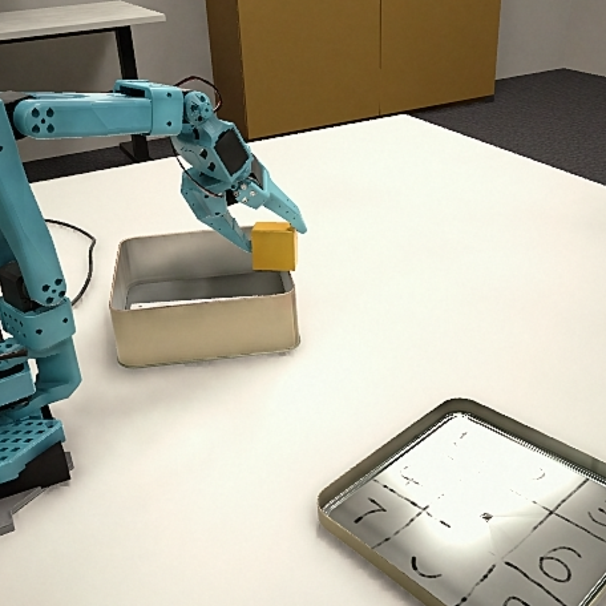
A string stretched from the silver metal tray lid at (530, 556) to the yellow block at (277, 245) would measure 13.5 inches.
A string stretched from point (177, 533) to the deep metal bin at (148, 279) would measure 15.2 inches.
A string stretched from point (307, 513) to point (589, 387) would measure 10.8 inches.
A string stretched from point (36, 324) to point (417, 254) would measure 19.0 inches.
